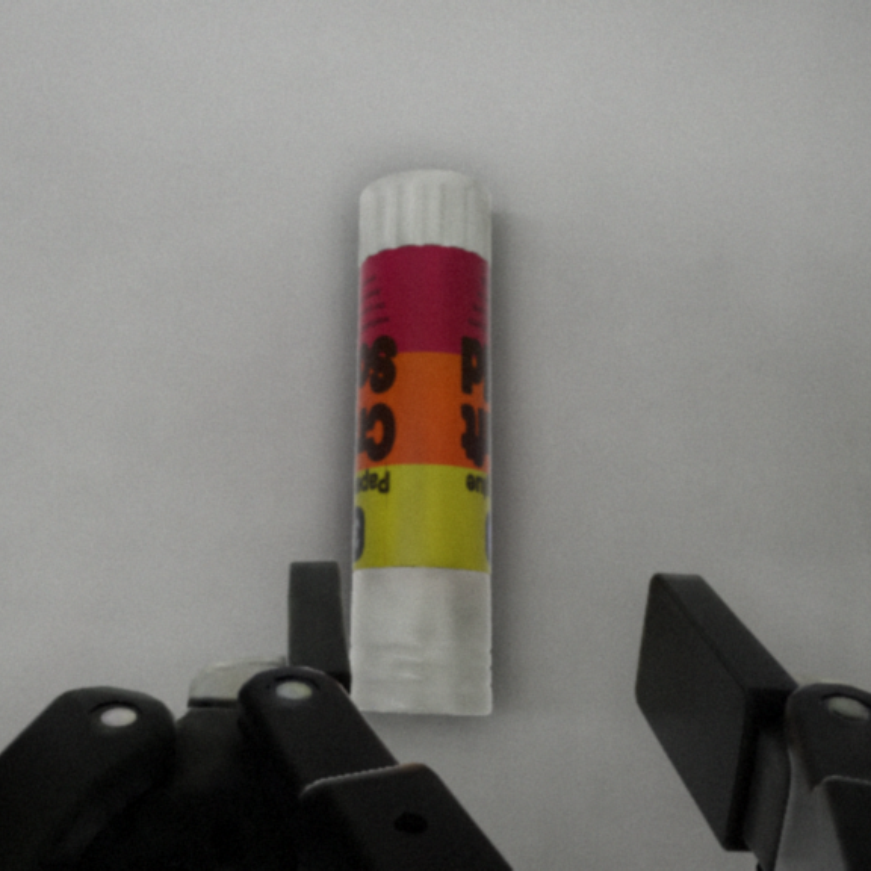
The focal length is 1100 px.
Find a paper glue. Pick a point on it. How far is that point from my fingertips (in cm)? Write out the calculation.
Where the fingertips would meet: at (484, 621), depth ≈ 16.8 cm
Paper glue: at (398, 457), depth ≈ 22.6 cm
Ahead = object depth - fingertip depth = 22.6 - 16.8 = 5.8 cm
Right of the fingertips ≈ -0.8 cm
Down from the fingertips ≈ -2.4 cm
Total distance = sqrt(ahead^2 + right^2 + down^2) = sqrt(5.8^2 + (-0.8)^2 + (-2.4)^2) = 6.3 cm
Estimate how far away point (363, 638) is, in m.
0.223
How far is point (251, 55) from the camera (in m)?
0.274
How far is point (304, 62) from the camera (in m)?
0.274
